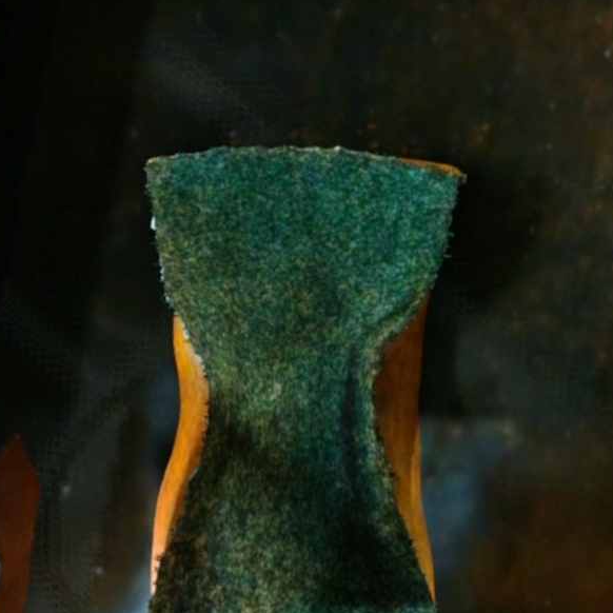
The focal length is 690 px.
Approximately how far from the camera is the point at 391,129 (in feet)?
0.472

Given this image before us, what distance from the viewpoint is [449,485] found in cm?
14.4

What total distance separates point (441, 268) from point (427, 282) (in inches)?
1.00

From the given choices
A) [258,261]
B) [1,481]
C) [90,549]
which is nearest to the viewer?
[1,481]

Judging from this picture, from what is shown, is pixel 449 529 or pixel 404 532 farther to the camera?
pixel 449 529

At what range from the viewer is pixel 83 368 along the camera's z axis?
142 mm

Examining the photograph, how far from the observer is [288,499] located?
0.119 m

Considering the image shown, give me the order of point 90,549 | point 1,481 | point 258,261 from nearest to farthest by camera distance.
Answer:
point 1,481 < point 258,261 < point 90,549

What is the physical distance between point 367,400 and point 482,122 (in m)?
0.065

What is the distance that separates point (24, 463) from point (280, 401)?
4.2 centimetres

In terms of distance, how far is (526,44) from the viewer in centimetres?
14.4

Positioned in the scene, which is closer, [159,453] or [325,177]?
[325,177]

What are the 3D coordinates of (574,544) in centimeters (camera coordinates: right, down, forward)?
(5.6, 4.9, 14.4)

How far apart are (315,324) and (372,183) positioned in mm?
26

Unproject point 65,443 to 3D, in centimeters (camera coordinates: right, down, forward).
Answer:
(-4.9, 2.8, 14.2)

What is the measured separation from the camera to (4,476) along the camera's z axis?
9.6cm

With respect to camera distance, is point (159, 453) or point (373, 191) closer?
point (373, 191)

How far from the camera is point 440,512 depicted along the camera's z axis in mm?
143

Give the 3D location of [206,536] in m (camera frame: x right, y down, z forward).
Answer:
(-0.017, 0.039, 0.119)

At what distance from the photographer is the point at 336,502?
11.9 centimetres

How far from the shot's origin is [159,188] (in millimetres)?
115

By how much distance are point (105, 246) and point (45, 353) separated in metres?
0.025
